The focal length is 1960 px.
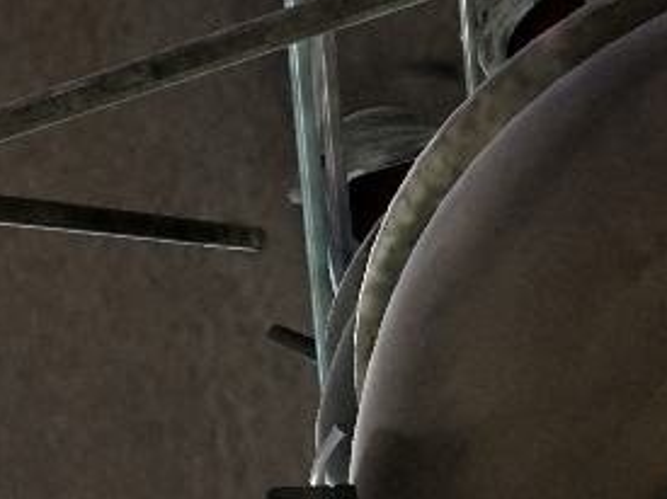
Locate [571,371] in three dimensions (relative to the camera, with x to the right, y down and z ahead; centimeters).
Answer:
(1.6, 0.8, 13.3)

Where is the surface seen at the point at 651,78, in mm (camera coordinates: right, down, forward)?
(26, -14, 160)

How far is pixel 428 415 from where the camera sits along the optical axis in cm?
14.3

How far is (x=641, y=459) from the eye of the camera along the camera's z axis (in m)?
0.124

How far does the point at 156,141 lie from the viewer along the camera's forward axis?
0.997 meters

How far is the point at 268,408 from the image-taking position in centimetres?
101.3

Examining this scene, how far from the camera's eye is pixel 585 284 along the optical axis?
0.138 m

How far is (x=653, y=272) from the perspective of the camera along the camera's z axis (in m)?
0.135

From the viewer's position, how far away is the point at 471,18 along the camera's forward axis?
35.9 cm

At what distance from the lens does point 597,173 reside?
150 millimetres

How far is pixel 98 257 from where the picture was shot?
1.019 metres
